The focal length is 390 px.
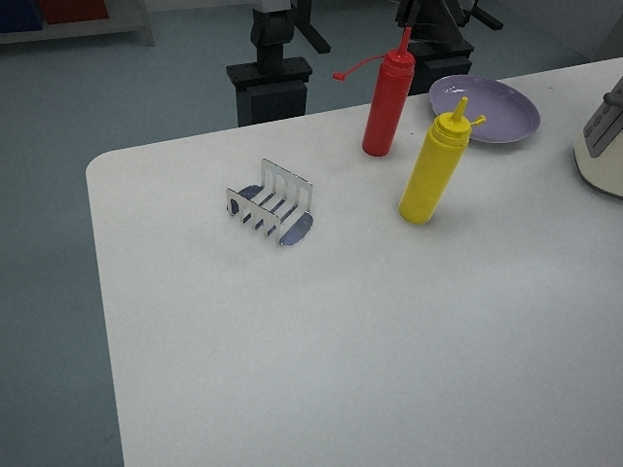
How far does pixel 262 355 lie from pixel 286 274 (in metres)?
0.101

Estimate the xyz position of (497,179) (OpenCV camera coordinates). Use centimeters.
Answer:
(29.0, -8.4, 60.6)

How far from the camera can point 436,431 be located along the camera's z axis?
1.217 ft

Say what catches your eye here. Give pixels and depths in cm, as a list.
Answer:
- red squeeze bottle (390, 95): 52.7 cm
- yellow squeeze bottle (426, 191): 48.1 cm
- bread rack (287, 175): 50.1 cm

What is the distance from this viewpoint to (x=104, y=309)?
1.367ft

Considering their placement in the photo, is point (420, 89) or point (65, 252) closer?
point (420, 89)

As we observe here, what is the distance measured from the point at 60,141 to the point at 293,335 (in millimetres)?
1609

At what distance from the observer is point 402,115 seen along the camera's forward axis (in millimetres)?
691

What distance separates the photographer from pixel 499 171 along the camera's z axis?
24.33 inches

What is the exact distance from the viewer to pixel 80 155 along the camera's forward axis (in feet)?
5.067

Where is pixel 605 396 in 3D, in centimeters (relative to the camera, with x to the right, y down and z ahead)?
(30.8, 17.0, 40.7)

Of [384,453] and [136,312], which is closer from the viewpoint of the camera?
[384,453]

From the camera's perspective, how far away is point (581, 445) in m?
0.375

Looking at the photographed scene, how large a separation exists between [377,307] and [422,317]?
5.3 cm

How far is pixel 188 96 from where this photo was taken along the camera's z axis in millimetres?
1850

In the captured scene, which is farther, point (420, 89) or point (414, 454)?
point (420, 89)

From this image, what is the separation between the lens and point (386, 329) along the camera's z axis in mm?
432

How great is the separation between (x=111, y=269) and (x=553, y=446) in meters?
0.494
